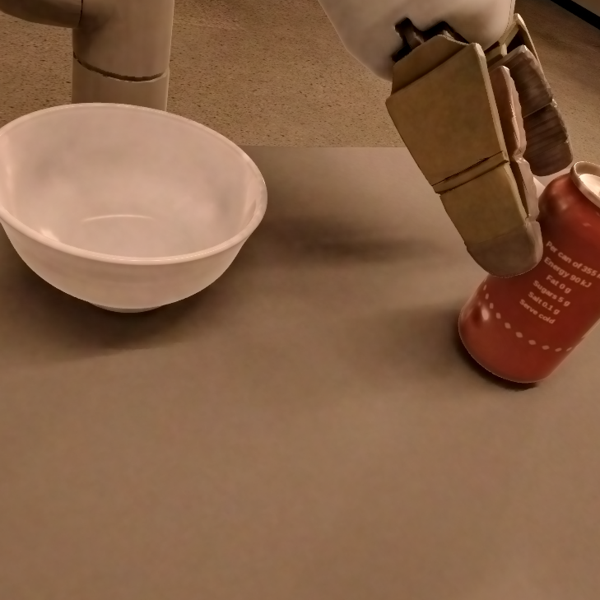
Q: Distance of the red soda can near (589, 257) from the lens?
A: It's about 255 mm away.
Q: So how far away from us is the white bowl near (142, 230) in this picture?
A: The depth is 324 mm.
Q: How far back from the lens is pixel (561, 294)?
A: That's 272 mm.
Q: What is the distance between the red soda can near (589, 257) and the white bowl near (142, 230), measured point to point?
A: The distance is about 238 mm.
